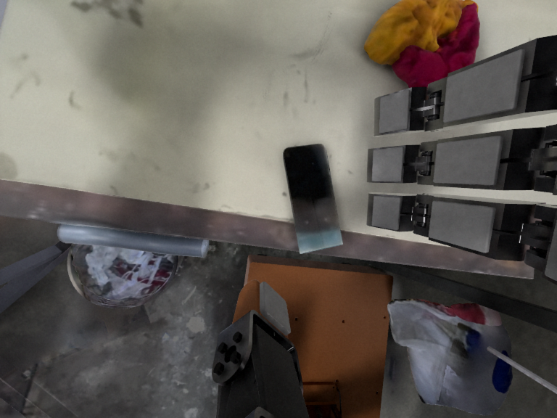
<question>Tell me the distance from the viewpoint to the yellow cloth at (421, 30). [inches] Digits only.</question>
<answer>8.3</answer>
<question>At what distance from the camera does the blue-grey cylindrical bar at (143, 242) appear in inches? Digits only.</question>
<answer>7.8</answer>
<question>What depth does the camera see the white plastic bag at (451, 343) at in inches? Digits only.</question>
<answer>24.5</answer>
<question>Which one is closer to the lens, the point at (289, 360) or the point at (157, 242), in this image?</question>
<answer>point at (289, 360)</answer>
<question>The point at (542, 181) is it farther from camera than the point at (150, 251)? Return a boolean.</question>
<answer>False</answer>
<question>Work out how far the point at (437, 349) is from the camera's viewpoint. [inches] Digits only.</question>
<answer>25.5</answer>
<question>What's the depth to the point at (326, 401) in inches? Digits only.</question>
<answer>29.6</answer>
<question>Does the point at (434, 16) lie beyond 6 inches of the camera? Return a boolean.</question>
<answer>True</answer>
